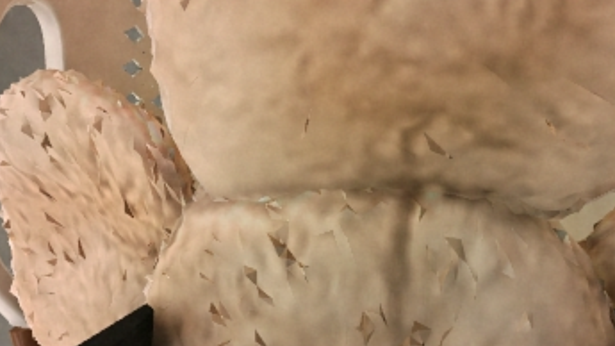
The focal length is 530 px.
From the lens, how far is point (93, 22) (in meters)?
0.200

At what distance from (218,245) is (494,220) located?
0.047 meters

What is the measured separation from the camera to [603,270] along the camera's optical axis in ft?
0.323

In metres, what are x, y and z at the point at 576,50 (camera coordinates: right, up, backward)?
(0.036, 0.016, -0.068)

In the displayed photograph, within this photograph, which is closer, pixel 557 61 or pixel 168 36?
pixel 557 61

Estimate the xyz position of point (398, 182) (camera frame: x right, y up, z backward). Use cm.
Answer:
(1.5, -0.2, -8.5)

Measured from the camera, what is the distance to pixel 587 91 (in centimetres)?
7.0

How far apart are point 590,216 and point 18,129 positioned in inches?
9.21

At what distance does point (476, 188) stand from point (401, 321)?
24 millimetres

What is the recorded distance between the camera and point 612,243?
0.098 metres

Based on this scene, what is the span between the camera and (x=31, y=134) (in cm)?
12.4

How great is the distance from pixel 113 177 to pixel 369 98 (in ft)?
0.208

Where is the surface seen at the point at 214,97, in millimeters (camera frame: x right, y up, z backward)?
(-15, 12, -90)

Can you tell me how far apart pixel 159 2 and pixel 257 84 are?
0.084 ft

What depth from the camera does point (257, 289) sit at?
0.287 ft

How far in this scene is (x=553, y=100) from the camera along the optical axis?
0.235 ft

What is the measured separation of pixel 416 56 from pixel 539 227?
0.037m

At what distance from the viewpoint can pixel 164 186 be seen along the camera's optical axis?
0.364 feet

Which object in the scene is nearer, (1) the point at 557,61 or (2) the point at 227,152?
(1) the point at 557,61

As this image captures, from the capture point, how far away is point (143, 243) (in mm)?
121
